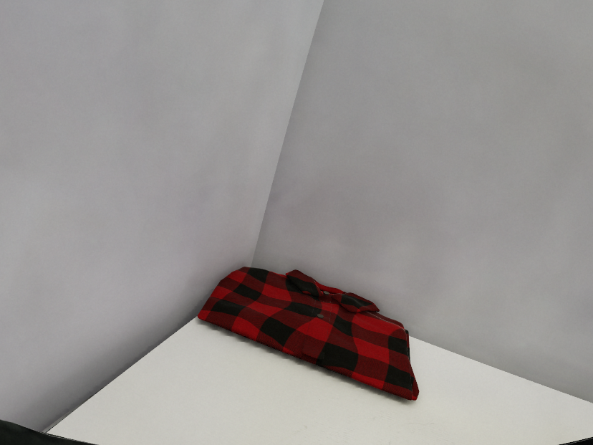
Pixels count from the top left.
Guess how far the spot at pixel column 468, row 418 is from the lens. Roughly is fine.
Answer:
It's 18 inches away.
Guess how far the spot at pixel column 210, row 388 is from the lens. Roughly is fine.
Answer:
It's 16 inches away.
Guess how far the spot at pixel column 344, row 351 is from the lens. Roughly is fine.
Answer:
It's 20 inches away.
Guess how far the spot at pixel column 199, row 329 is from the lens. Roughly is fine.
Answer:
It's 20 inches away.
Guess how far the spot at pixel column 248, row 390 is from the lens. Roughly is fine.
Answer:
It's 17 inches away.
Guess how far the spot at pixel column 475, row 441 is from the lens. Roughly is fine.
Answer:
It's 16 inches away.
